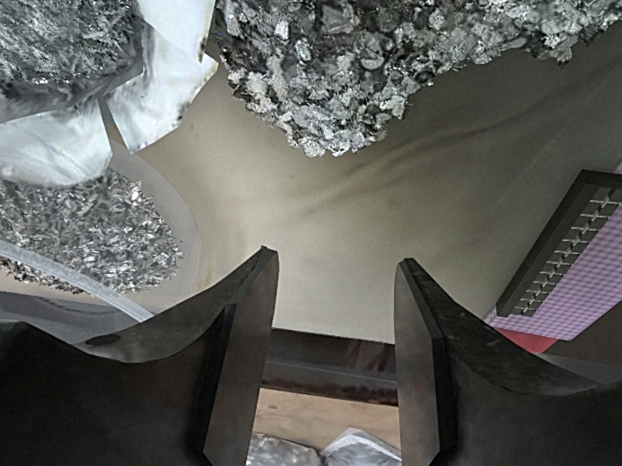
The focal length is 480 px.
more remote of point (3, 140) and point (211, 350) - point (3, 140)
more remote of point (284, 294) and the dark narrow bar at (548, 256) - point (284, 294)
more remote of point (487, 414) and point (477, 170) - point (477, 170)
point (505, 368) distance from viewpoint - 0.071 metres
point (173, 395) depth estimate - 0.070 metres
distance from the dark narrow bar at (548, 256) to point (284, 294) - 0.134 metres
